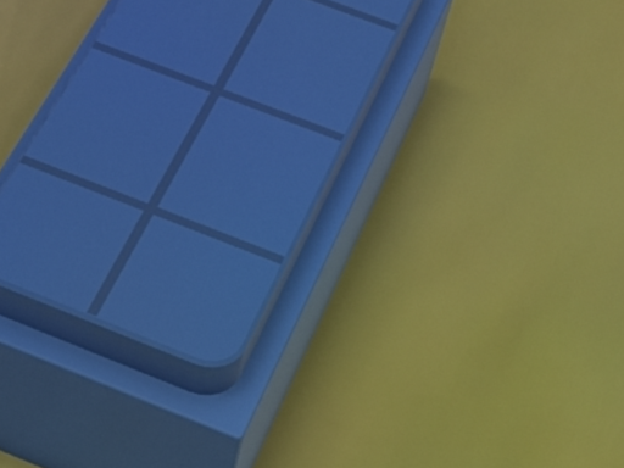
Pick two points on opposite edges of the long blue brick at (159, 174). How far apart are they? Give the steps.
True size: about 3.5 cm
Edge pixels: (34, 117), (347, 261)
Size in pixels = sqrt((347 - 34)^2 + (261 - 117)^2) = 345 px
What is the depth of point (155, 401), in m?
0.16
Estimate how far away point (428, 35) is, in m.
0.19
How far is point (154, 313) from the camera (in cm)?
15.6
